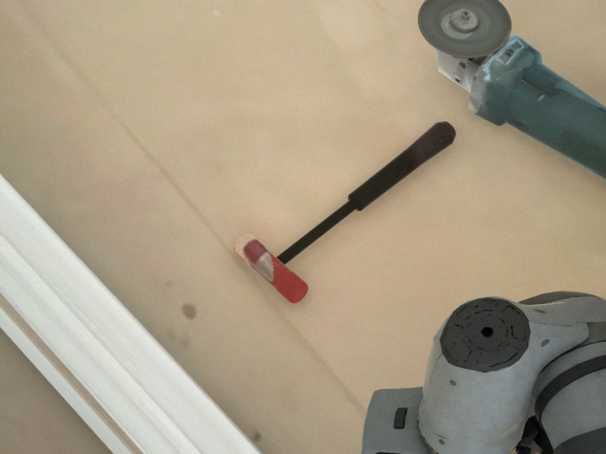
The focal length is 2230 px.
The distance from the camera to the teal angle grinder near (501,74) is 2.40 meters.
From where the picture was taken, the red headed mallet near (384,179) is about 2.37 meters away.
The teal angle grinder near (501,74) lies at a distance from pixel (266,267) of about 0.34 meters.
The z-distance from the camera to pixel (588,356) is 1.76 meters.
The z-distance from the camera to pixel (553,106) is 2.39 meters.
Seen from the camera, pixel (60,377) lies at a depth of 2.18 meters.
A string stretched from the red headed mallet near (384,179) to pixel (100,355) would measure 0.39 meters.
From where the picture was taken, pixel (553,134) is about 2.40 meters away.
